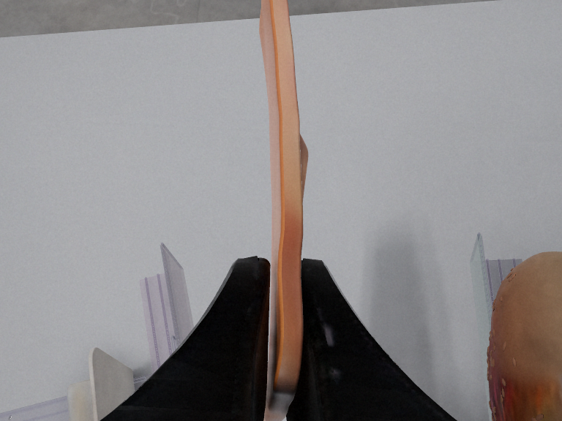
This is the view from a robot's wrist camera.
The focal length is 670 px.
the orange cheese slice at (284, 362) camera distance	9.0 centimetres.
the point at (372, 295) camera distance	28.8 centimetres.
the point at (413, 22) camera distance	34.8 centimetres.
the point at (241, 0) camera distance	138.2 centimetres.
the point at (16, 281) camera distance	31.7 centimetres.
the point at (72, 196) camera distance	33.3 centimetres.
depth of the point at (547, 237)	28.7 centimetres.
